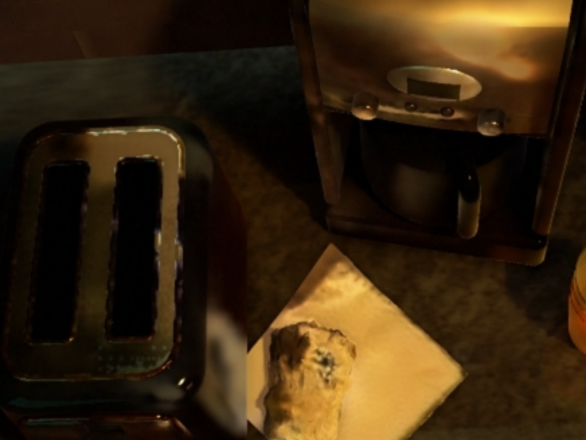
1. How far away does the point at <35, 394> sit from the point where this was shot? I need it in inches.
30.1
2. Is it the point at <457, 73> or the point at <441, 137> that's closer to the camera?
point at <457, 73>
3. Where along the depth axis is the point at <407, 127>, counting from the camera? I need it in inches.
32.4
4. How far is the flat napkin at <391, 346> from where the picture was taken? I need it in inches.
36.9
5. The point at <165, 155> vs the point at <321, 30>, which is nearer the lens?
point at <321, 30>
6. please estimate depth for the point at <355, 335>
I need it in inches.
37.2
